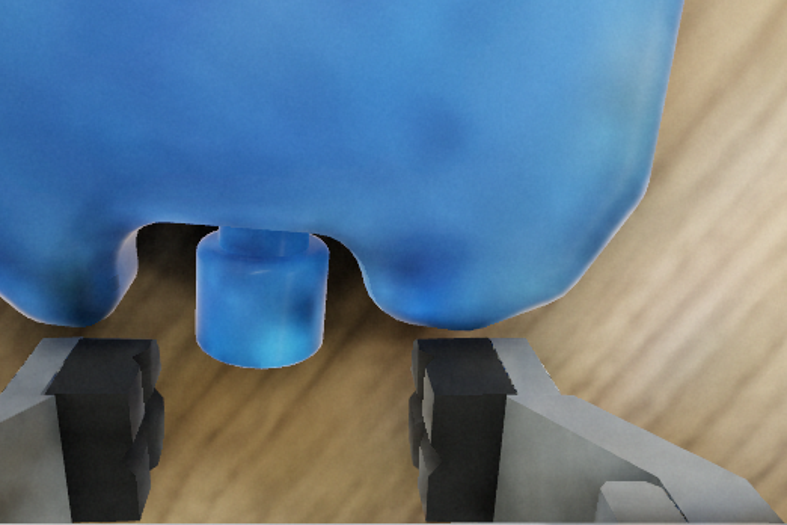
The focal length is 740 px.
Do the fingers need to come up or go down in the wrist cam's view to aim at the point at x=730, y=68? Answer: That's a move up.
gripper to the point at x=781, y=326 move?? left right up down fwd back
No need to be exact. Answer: Estimate: 0.08 m right, 0.00 m up and 0.01 m forward.
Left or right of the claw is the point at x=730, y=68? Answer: Should be right.
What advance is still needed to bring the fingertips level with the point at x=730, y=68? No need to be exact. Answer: Still 0.01 m.
